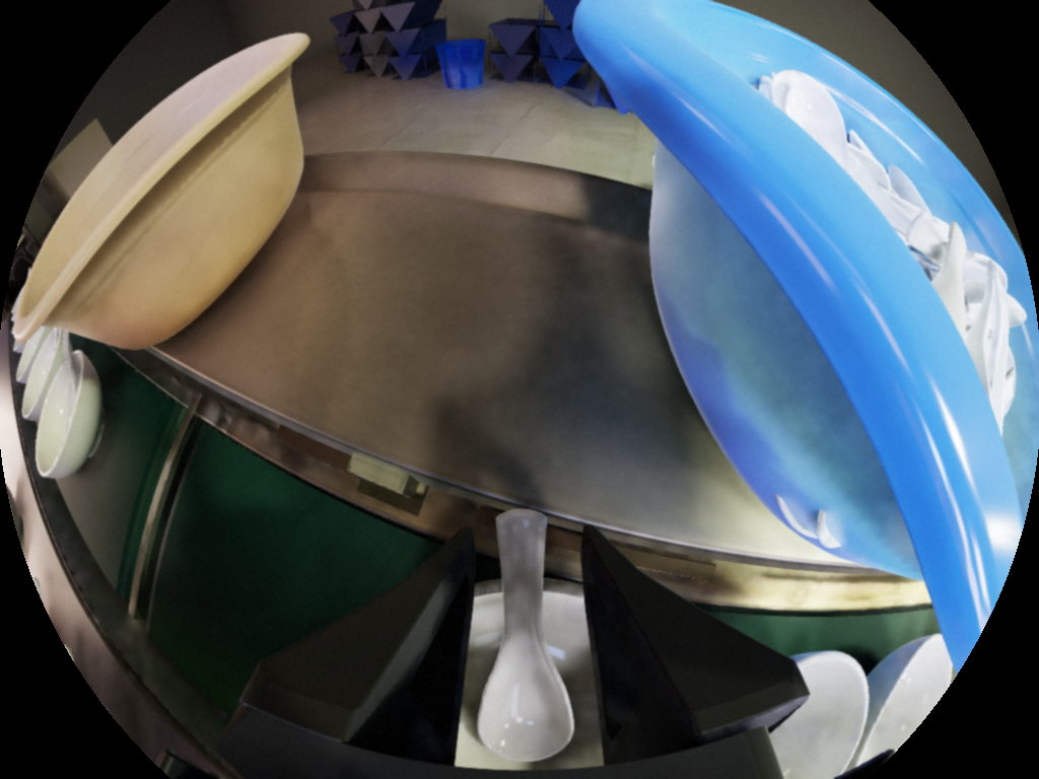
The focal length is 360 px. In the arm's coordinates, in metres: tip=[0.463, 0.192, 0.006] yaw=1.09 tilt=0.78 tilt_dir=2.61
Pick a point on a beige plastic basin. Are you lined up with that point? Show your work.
Beige plastic basin: at (170, 175)
Going straight down, the gripper lands at: (523, 542)
Offset right in the picture ≈ -0.146 m
Offset up in the picture ≈ 0.113 m
Picture right, in the arm's axes = (cos(yaw), sin(yaw)) = (cos(1.09), sin(1.09)) = (0.462, 0.887)
Picture up, in the arm's axes = (-sin(yaw), cos(yaw)) = (-0.887, 0.462)
Move = offset right × picture right + offset up × picture up = -0.146 × (0.462, 0.887) + 0.113 × (-0.887, 0.462) = (-0.168, -0.077) m
Goal = tip + move = (0.463, 0.192) + (-0.168, -0.077) = (0.295, 0.115) m
Length of the move = √((-0.168)² + (-0.077)²) = 0.185 m
Lined up (within 0.02 m)? 0.185 ≥ 0.02, so no
